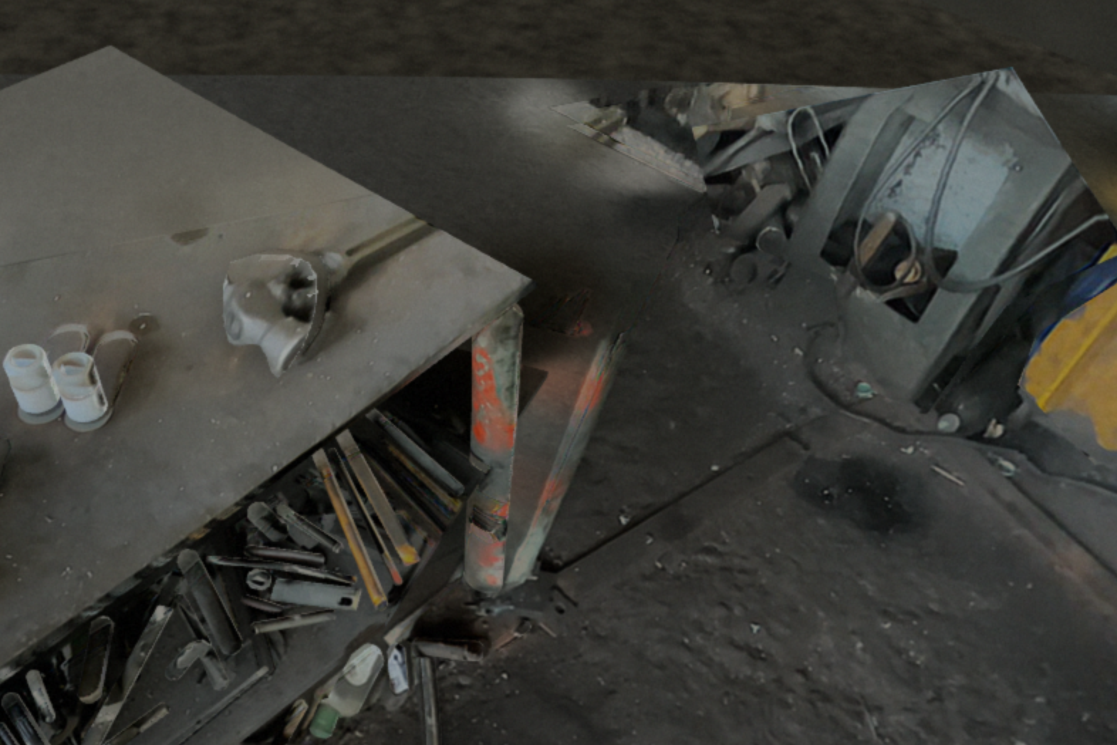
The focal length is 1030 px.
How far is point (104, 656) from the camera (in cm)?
99.5
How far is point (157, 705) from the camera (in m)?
0.97
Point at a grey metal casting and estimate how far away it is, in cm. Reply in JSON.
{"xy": [250, 287], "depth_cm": 95.4}
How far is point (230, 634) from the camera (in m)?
1.01
